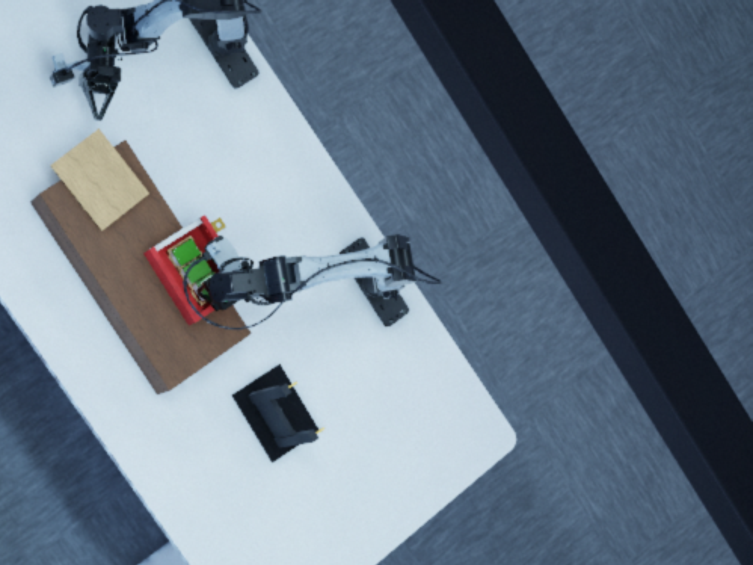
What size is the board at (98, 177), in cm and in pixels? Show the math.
True size ≈ 16.8 cm
Opposite edges: (74, 146), (125, 212)
Size in pixels = √((125 − 74)² + (212 − 146)²) = 83 px
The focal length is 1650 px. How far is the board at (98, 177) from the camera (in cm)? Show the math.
Distance = focal length × true size / size in pixels = 1650 × 16.8 / 83 = 334.0 cm
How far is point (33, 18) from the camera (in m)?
3.452
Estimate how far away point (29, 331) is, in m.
3.377
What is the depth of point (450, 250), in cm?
459.0
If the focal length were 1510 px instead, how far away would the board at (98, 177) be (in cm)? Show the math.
Distance = focal length × true size / size in pixels = 1510 × 16.8 / 83 = 305.6 cm
